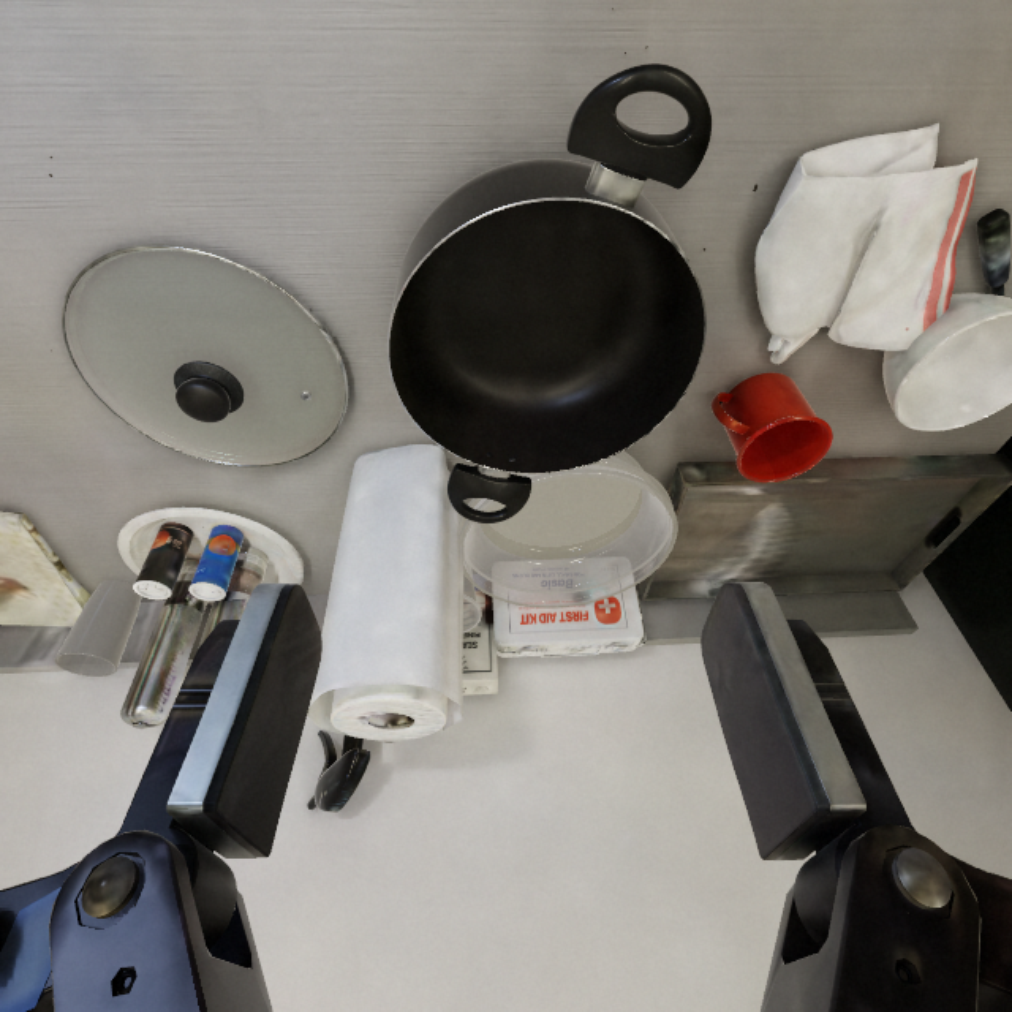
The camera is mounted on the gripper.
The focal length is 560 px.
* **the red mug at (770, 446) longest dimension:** 11.4 cm.
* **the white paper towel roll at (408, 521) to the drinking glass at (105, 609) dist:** 51.4 cm.
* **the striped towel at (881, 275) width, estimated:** 16.6 cm.
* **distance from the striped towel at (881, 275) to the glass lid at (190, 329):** 59.0 cm.
